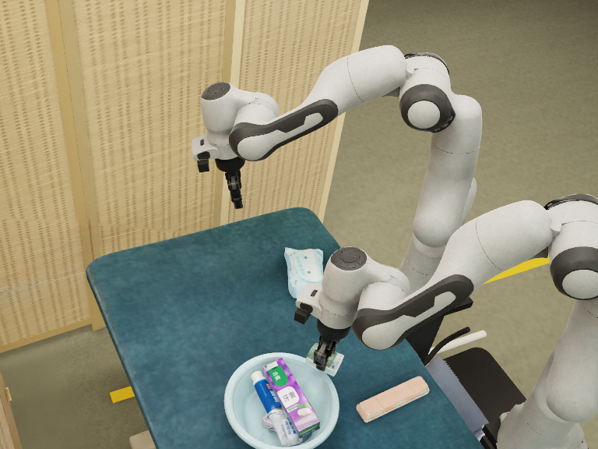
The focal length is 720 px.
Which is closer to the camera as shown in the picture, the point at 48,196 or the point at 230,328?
the point at 230,328

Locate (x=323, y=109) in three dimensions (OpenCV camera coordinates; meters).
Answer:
(0.053, -0.247, 1.544)

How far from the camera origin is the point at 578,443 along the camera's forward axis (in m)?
1.667

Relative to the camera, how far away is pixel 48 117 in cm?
197.7

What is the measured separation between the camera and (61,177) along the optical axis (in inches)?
84.15

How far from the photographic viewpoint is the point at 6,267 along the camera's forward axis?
7.452 ft

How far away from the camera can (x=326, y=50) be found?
7.975 ft

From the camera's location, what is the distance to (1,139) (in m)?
1.951

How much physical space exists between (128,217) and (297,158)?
2.253 ft

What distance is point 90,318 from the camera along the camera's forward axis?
2.637 meters

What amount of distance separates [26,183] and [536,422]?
1516 mm

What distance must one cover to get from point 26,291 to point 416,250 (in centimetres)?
133.5

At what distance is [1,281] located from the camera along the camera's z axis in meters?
2.300

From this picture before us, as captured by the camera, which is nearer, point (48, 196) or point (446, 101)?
point (446, 101)

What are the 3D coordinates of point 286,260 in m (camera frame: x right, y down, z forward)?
(-0.034, 0.102, 2.027)

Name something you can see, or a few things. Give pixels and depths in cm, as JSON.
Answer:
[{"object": "pink toothbrush case", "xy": [391, 402], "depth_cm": 172.8}, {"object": "purple toothpaste box", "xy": [279, 372], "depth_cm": 165.9}]

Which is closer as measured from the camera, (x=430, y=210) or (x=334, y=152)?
(x=430, y=210)

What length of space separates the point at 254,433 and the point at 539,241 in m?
0.797
